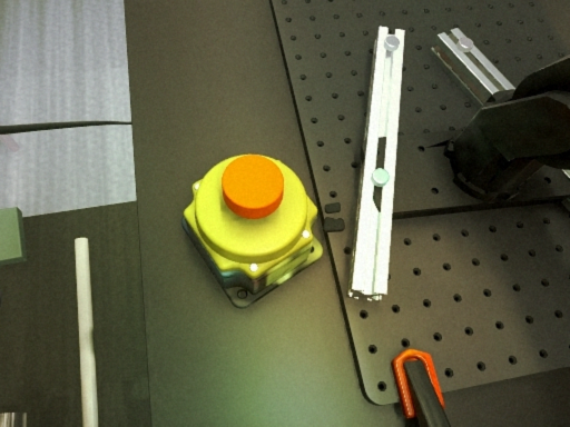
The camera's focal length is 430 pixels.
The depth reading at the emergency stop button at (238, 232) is 283 millimetres.
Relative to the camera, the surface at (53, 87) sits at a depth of 1414 millimetres.
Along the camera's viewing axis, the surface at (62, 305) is 1130 millimetres out.
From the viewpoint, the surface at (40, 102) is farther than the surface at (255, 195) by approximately 1122 millimetres.
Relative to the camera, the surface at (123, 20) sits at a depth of 1561 millimetres.
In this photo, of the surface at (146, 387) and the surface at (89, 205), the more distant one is the surface at (89, 205).
